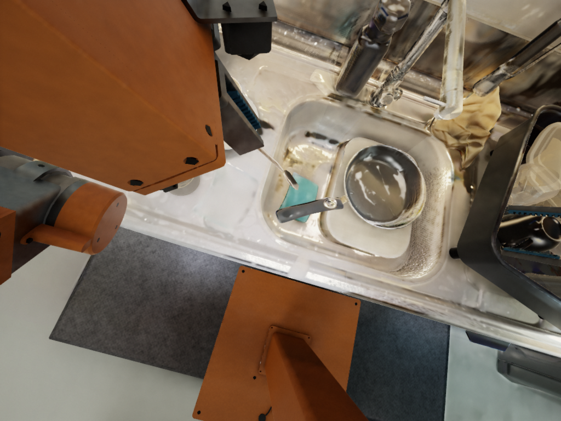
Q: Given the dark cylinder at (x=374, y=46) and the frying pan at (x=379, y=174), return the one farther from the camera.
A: frying pan
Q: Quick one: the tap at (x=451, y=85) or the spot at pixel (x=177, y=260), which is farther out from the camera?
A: spot at pixel (x=177, y=260)
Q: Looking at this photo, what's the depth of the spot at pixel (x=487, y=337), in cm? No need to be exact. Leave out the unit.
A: 51
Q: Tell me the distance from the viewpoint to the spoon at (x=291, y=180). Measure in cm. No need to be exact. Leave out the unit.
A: 29
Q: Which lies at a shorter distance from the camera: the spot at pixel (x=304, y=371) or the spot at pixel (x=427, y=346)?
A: spot at pixel (x=304, y=371)
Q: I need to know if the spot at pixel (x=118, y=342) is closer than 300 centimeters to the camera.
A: Yes.
